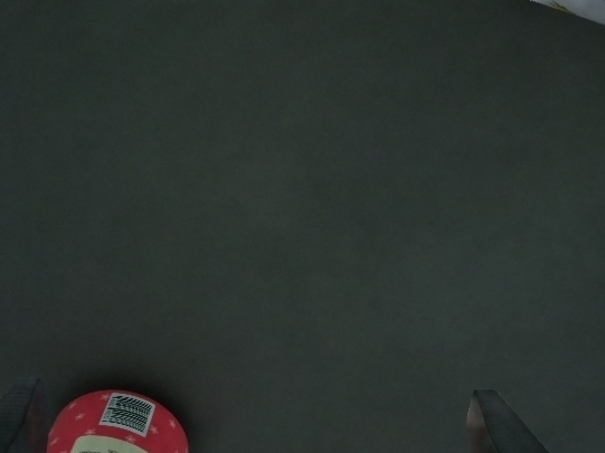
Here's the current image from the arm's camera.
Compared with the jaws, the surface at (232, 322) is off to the left.
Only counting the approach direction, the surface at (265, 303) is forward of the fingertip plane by 137 mm.
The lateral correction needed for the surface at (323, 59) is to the right.
